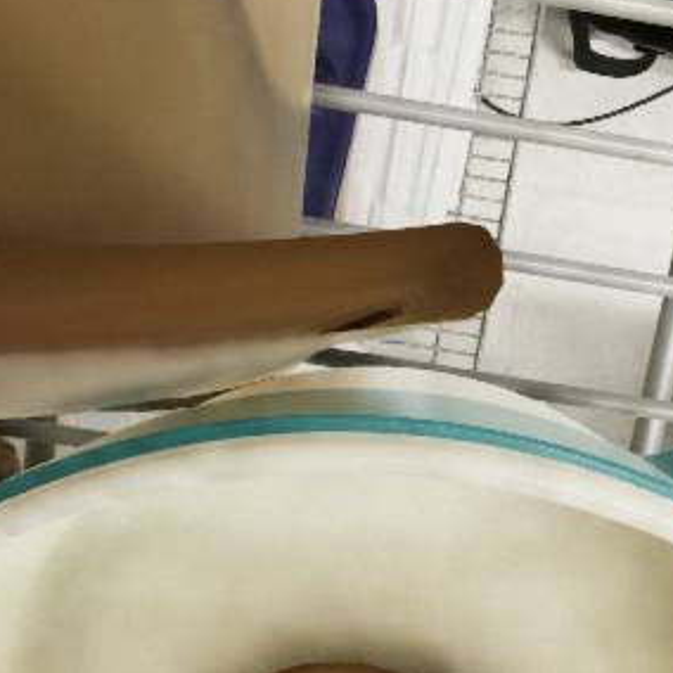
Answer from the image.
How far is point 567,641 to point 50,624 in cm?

8.4

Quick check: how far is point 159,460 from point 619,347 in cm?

85.2

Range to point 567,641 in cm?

10.2

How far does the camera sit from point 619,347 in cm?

81.0

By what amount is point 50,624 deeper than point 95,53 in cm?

7.5

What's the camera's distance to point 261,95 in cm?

6.8

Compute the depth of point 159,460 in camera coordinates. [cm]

4.7

